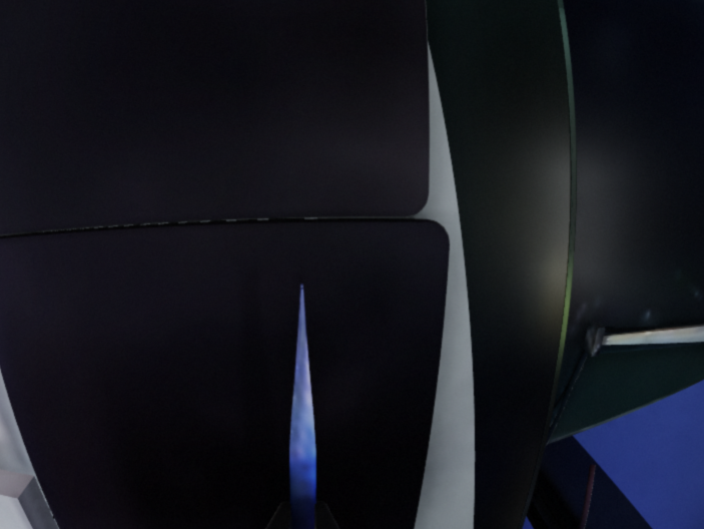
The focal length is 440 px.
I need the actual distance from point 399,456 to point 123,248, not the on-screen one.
11.1 cm
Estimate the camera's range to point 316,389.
13.0 cm
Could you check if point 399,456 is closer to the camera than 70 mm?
No
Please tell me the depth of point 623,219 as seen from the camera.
26.1 cm
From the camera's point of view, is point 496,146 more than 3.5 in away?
Yes
